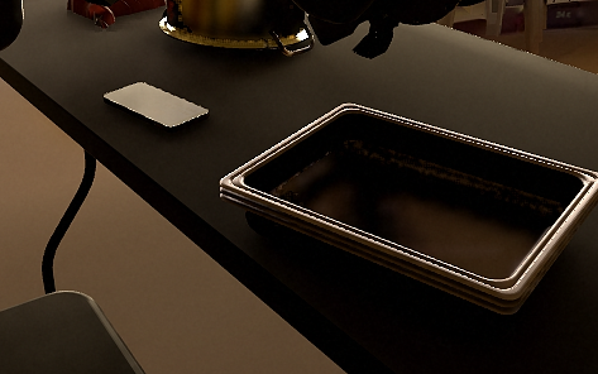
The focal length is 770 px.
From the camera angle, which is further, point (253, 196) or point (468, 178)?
point (468, 178)

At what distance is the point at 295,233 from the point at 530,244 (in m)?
0.24

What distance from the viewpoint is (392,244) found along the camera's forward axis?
2.357ft

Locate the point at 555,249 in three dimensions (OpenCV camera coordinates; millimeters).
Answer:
(231, 56, 721)

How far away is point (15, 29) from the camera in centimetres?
73.2

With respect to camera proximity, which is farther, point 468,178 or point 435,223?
point 468,178

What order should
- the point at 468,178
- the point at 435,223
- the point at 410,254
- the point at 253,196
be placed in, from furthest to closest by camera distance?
the point at 468,178 > the point at 435,223 > the point at 253,196 > the point at 410,254

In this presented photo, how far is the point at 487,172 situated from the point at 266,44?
0.53 m

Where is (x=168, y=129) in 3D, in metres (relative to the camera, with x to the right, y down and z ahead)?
(-0.179, -0.079, 1.053)

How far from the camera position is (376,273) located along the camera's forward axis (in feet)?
2.47

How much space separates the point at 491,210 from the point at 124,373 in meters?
0.62

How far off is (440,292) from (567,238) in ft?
0.45

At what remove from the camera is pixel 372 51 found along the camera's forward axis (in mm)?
1075

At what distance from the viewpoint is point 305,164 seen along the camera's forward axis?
919 mm

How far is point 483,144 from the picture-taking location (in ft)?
2.94

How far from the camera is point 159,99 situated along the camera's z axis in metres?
1.13

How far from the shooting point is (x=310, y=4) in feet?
1.92
